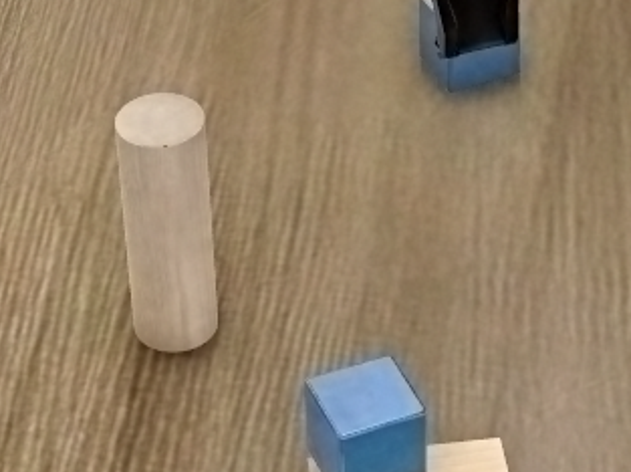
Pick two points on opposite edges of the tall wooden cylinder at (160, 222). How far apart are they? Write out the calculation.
True size ~ 2.9 cm
Edges: (125, 225), (211, 219)
Size in pixels = sqrt((211 - 125)**2 + (225 - 219)**2) = 86 px
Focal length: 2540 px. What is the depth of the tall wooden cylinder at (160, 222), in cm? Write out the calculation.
Depth = focal length * true size / size in pixels = 2540 * 2.9 / 86 = 85.7 cm
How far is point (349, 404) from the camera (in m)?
0.778
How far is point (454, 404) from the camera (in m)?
0.860
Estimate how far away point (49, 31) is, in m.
1.034
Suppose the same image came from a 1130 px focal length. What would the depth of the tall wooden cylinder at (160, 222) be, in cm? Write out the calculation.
Depth = focal length * true size / size in pixels = 1130 * 2.9 / 86 = 38.1 cm
